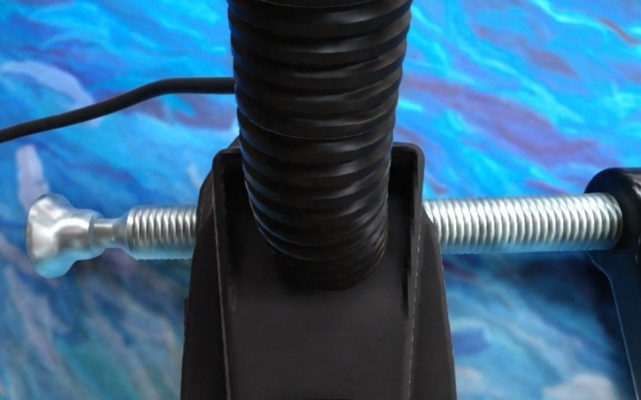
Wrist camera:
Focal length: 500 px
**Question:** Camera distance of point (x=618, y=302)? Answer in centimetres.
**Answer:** 13.9 cm

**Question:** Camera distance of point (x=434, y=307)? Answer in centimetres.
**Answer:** 9.8 cm

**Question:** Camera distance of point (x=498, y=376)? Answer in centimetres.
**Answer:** 14.8 cm

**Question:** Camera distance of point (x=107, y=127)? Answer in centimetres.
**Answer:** 17.0 cm

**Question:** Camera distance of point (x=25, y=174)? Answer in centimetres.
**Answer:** 16.6 cm

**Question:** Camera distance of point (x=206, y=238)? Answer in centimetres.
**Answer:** 9.9 cm

